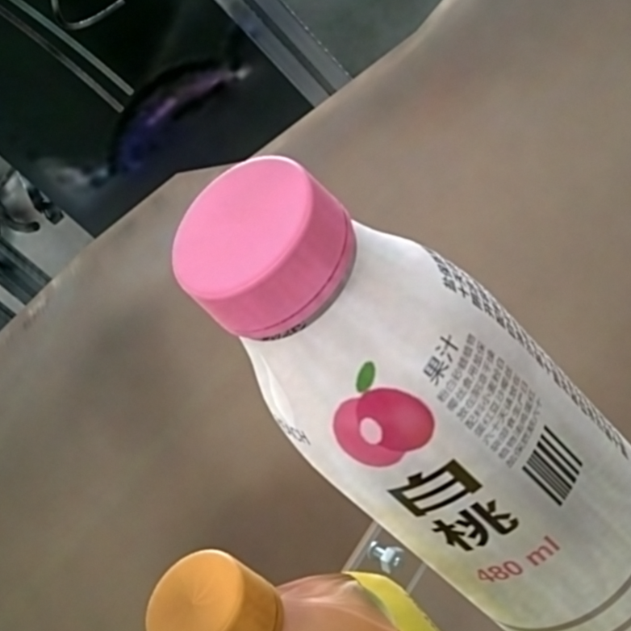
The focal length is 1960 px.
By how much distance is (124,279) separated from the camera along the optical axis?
103.6 cm

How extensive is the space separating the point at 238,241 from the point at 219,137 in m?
1.570

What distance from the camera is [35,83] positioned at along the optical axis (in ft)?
6.155

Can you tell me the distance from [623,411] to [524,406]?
342mm

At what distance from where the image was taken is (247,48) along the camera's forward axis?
1946mm

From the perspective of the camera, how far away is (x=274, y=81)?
1.981m

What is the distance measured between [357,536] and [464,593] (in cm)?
32.9

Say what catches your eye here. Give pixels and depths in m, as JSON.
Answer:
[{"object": "bottle", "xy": [582, 532], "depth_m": 0.499}]

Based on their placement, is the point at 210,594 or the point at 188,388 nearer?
the point at 210,594

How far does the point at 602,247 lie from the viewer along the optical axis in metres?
0.860

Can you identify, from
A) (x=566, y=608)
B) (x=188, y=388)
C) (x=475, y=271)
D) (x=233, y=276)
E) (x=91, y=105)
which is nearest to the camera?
(x=233, y=276)

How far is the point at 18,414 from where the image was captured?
1.025 metres

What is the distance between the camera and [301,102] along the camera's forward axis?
79.11 inches

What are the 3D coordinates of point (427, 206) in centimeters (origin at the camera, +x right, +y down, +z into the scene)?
(5.3, -5.2, 93.6)

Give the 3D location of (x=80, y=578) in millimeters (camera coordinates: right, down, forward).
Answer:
(-112, 126, 933)

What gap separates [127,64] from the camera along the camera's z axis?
1903 mm

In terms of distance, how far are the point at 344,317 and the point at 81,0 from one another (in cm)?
145.2

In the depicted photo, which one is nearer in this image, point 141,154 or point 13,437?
point 13,437
